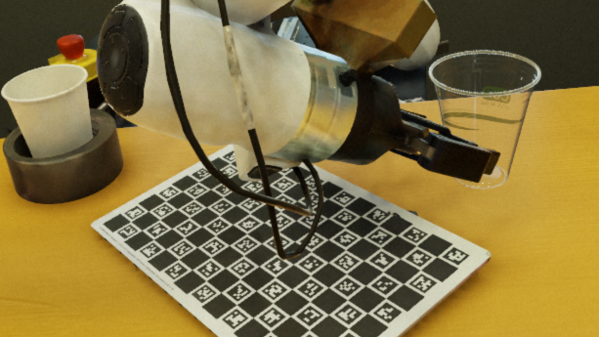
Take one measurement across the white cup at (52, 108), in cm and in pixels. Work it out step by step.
True span ≈ 7.6 cm
Opposite edges: (19, 125), (86, 92)
Apparent span = √((86 - 19)² + (125 - 92)²) = 75 px
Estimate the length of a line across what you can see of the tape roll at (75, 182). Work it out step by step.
True span ≈ 11.6 cm
Opposite edges: (9, 172), (120, 145)
Apparent span = √((120 - 9)² + (172 - 145)²) = 114 px
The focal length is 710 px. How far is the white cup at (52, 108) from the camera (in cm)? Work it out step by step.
Depth = focal length · true span / apparent span = 710 · 7.6 / 75 = 71.9 cm
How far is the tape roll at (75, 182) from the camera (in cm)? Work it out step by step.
Depth = focal length · true span / apparent span = 710 · 11.6 / 114 = 72.2 cm
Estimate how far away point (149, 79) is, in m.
0.434
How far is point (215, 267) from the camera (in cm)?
58.7
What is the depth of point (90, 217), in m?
0.697
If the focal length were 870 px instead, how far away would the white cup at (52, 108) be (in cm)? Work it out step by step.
Depth = focal length · true span / apparent span = 870 · 7.6 / 75 = 88.2 cm
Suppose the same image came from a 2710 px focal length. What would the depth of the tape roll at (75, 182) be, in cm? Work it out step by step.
Depth = focal length · true span / apparent span = 2710 · 11.6 / 114 = 275.8 cm
